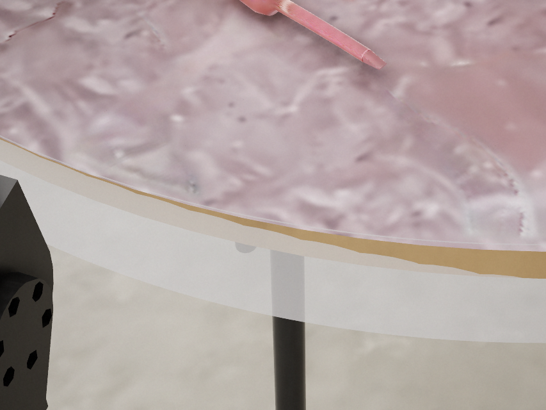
**Report the depth value at the screwdriver seen at <291, 8>. Tell me briefly.**
Around 69.1 cm.

**Is it more than 200 cm from the camera to point <303, 38>? Answer yes or no.**
No

**What distance separates point <89, 77> from the camera? Answer in a sentence.**
That's 69.1 cm.

